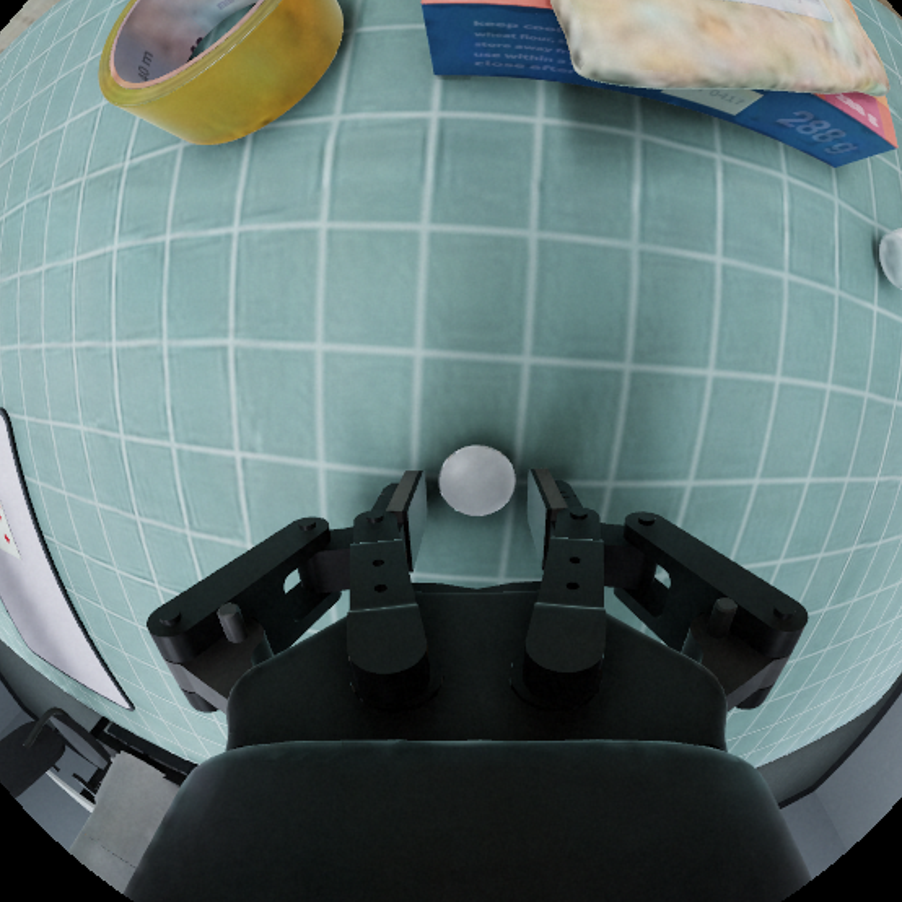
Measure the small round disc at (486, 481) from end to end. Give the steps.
Real span ≈ 2.9 cm
Endpoints: (437, 481), (515, 481)
Span in pixels = 515 - 437 = 78 px
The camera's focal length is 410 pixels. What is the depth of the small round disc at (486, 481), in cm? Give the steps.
Depth = focal length · real span / span in pixels = 410 · 2.9 / 78 = 15.2 cm
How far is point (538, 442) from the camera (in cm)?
15.0
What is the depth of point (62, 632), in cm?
20.5
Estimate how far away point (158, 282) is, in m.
0.141
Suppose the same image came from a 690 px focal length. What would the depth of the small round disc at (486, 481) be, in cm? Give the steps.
Depth = focal length · real span / span in pixels = 690 · 2.9 / 78 = 25.7 cm
